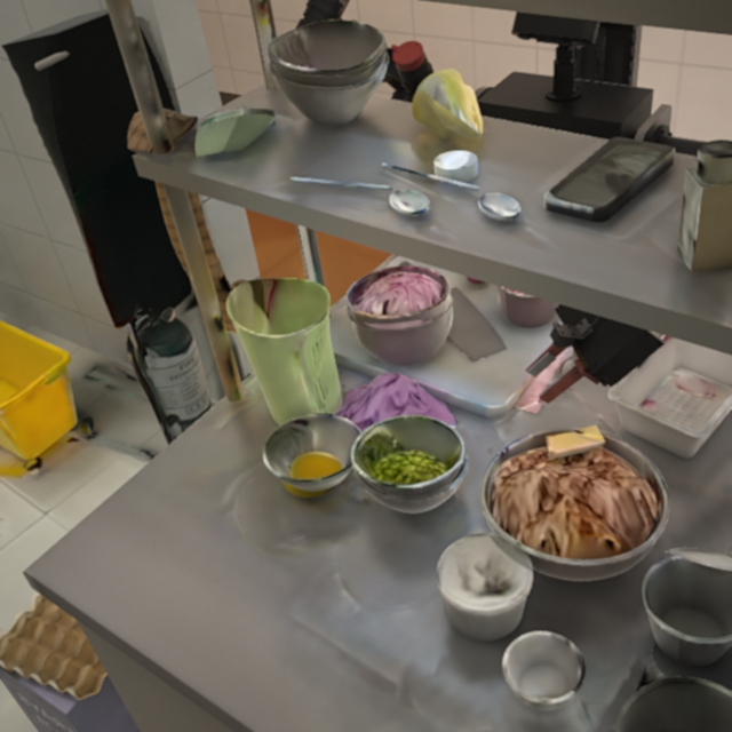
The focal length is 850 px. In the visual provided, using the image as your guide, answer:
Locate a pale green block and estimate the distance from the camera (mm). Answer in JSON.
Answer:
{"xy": [214, 132], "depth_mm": 1125}

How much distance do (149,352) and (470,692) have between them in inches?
59.86

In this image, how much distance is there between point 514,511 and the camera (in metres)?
1.113

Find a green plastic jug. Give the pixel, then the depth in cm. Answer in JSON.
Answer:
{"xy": [279, 337], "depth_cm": 124.7}

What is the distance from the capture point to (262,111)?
116.3cm

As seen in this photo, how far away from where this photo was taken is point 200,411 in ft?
8.068

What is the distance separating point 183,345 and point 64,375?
46.3 cm

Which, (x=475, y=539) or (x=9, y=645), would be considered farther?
(x=9, y=645)

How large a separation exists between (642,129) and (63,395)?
5.961 feet

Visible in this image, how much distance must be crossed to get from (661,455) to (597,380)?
230 mm

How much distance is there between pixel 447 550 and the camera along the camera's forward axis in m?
1.076

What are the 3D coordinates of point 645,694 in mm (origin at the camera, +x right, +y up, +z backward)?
(296, -348, -905)

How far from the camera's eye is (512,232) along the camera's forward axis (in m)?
0.909

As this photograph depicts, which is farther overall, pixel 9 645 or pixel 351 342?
pixel 9 645

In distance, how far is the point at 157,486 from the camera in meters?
1.337

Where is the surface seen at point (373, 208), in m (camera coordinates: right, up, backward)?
(0.009, 0.181, -0.984)

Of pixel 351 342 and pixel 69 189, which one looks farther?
pixel 69 189

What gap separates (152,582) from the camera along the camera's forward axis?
119.4cm

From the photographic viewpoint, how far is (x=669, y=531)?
45.65 inches

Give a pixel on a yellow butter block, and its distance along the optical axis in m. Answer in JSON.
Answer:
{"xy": [569, 447], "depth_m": 1.169}
